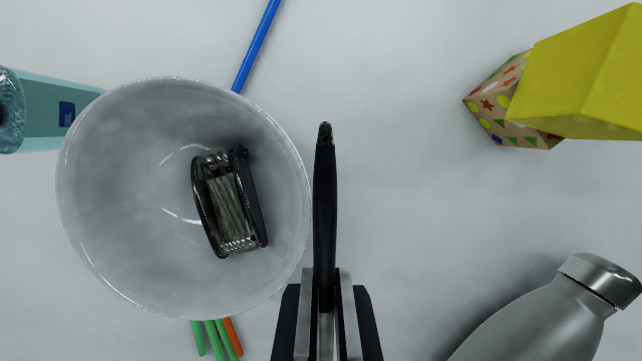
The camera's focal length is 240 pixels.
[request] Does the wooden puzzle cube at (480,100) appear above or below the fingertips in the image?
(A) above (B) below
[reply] (A) above
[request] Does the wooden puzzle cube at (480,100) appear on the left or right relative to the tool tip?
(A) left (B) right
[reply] (B) right
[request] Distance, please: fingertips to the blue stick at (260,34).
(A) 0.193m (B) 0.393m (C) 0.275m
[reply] (A) 0.193m
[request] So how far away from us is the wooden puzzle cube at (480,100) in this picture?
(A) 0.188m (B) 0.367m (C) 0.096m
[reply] (A) 0.188m
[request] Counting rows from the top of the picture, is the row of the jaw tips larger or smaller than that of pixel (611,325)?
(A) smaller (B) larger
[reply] (A) smaller
